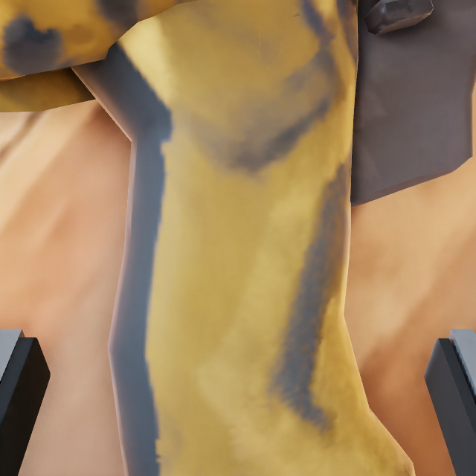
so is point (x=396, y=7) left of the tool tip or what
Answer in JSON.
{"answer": false}
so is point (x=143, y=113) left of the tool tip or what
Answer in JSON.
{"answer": true}
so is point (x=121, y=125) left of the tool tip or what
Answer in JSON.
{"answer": true}
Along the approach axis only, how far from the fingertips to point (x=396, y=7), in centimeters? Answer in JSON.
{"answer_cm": 3.1}
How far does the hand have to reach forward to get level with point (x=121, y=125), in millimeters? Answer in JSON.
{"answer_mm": 24}
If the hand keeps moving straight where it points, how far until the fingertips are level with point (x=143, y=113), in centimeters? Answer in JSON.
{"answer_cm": 1.8}
